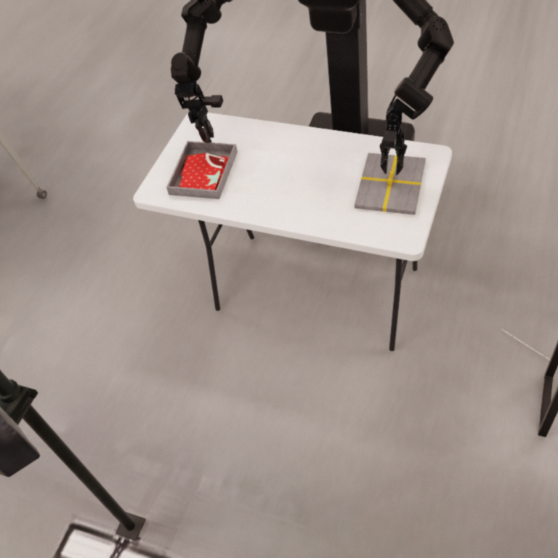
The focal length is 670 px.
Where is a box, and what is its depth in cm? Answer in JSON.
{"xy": [171, 187], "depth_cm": 271.0}
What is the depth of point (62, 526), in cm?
271.7
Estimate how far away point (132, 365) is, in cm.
315.0
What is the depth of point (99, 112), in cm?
438.3
